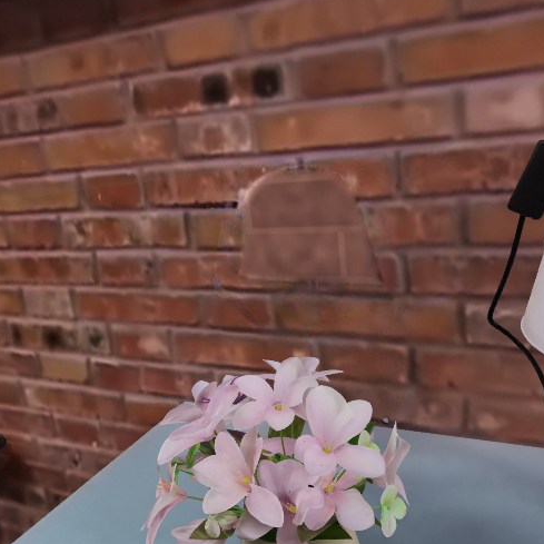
Measured in 3D, the distance from the spot at (289,504) to the spot at (512,203) is 0.29 m.
The camera sees the spot at (330,487) at a depth of 0.40 m.
Measured point to point, the spot at (288,367) and the spot at (343,482) are 0.10 m apart.
In the comparison between the spot at (288,367) and the spot at (366,409), the closer to the camera is the spot at (366,409).
